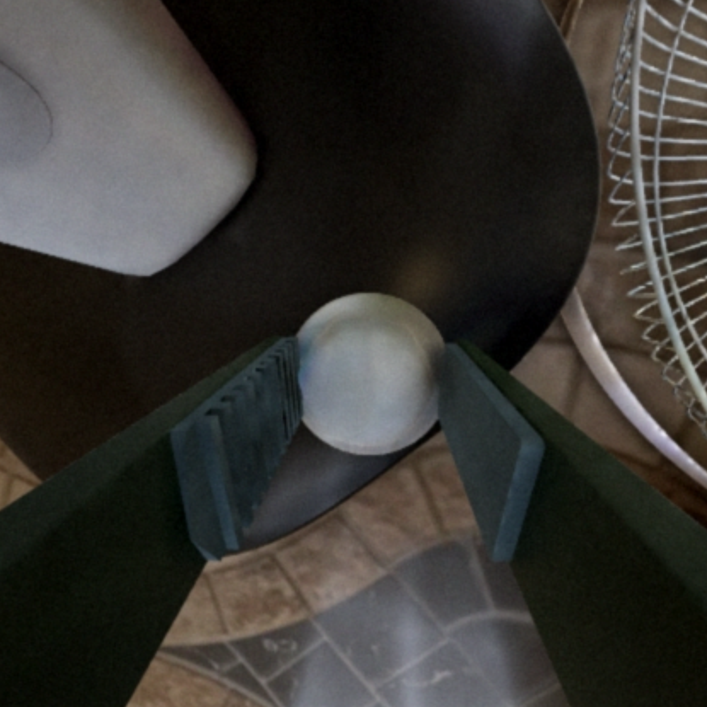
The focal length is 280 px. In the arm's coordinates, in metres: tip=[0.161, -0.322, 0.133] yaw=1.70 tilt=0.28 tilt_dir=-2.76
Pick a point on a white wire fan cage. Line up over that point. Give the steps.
White wire fan cage: at (634, 65)
Spot straight below the gripper: (379, 365)
Gap right in the picture ≈ 0.082 m
Gap up in the picture ≈ 0.102 m
Picture right, in the arm's axes = (cos(yaw), sin(yaw)) = (cos(1.70), sin(1.70)) = (-0.129, 0.992)
Picture up, in the arm's axes = (-sin(yaw), cos(yaw)) = (-0.992, -0.129)
Move = gap right × picture right + gap up × picture up = 0.082 × (-0.129, 0.992) + 0.102 × (-0.992, -0.129) = (-0.112, 0.068) m
New position = tip + move = (0.161, -0.322) + (-0.112, 0.068) = (0.049, -0.254) m
Length of the move = √((-0.112)² + 0.068²) = 0.131 m
Lined up before moving (within 0.02 m)? 0.131 ≥ 0.02, so no
